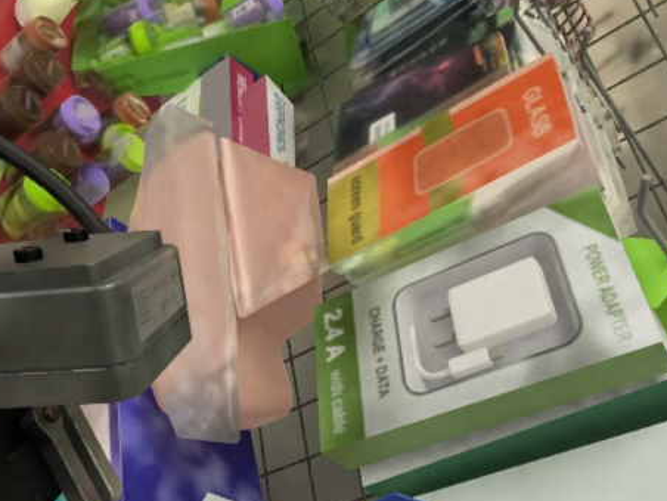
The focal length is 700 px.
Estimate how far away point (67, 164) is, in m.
0.702
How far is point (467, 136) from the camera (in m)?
0.423
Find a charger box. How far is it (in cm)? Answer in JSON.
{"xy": [418, 333], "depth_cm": 34.2}
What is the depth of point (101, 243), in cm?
15.1
